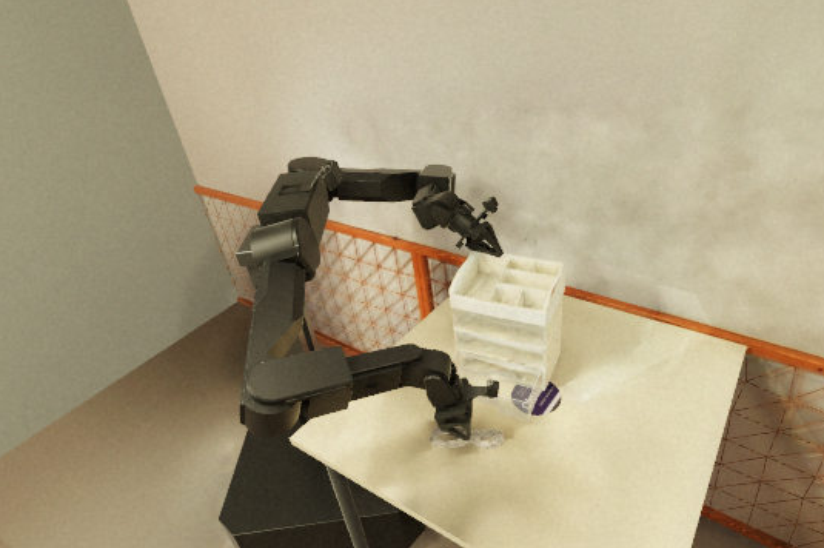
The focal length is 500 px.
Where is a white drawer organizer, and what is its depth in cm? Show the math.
Pixel: (518, 302)
Endpoints: (498, 413), (510, 254)
Apparent size = sqrt((510 - 498)^2 + (413 - 254)^2) = 159 px
Real size ≈ 37.7 cm
Depth = focal length * real size / apparent size = 500 * 37.7 / 159 = 118.6 cm
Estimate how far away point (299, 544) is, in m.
1.504
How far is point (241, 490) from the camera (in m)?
1.573
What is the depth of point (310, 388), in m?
0.822
